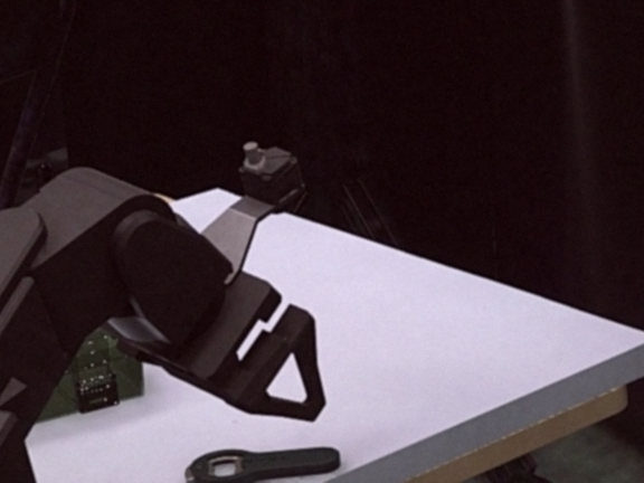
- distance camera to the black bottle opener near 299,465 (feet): 5.8
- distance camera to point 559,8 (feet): 10.5
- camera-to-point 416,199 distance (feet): 11.2
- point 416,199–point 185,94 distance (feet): 1.0
